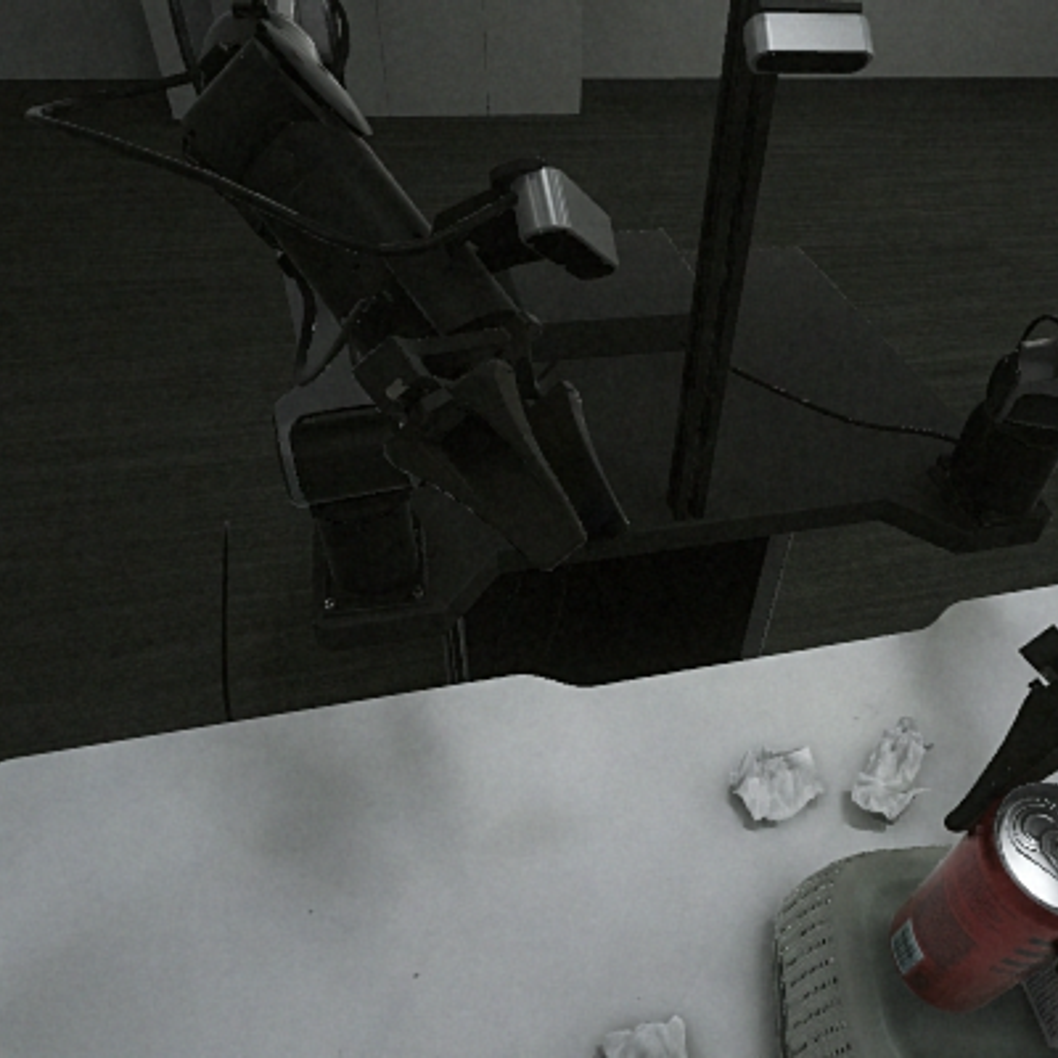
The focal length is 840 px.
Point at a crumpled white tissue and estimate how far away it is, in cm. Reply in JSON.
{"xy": [784, 778], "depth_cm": 61.0}
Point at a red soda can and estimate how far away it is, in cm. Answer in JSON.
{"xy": [1017, 866], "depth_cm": 32.3}
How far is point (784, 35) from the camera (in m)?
0.487
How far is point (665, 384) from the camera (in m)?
0.987
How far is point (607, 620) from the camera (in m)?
1.061
